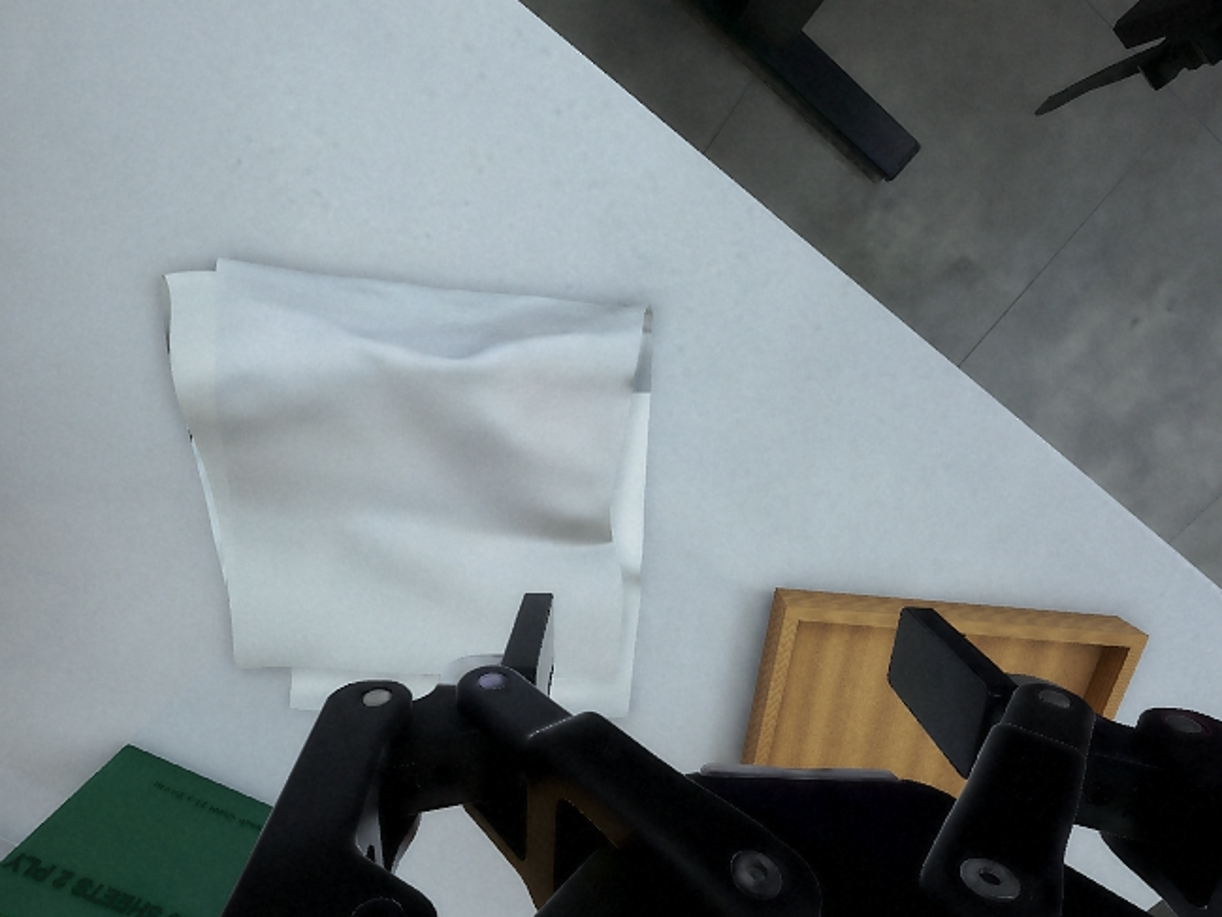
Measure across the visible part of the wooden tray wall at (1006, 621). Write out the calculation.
Real span ≈ 21.2 cm
Opposite edges: (785, 603), (1146, 633)
Apparent span = √((1146 - 785)² + (633 - 603)²) = 362 px
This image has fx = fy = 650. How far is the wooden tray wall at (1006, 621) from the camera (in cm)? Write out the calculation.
Distance from the camera = focal length × real span / apparent span = 650 × 21.2 / 362 = 38.1 cm
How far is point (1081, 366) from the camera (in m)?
1.175
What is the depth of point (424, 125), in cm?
30.3
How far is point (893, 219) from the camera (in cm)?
109.1
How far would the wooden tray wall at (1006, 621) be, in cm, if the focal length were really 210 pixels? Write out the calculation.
Distance from the camera = focal length × real span / apparent span = 210 × 21.2 / 362 = 12.3 cm
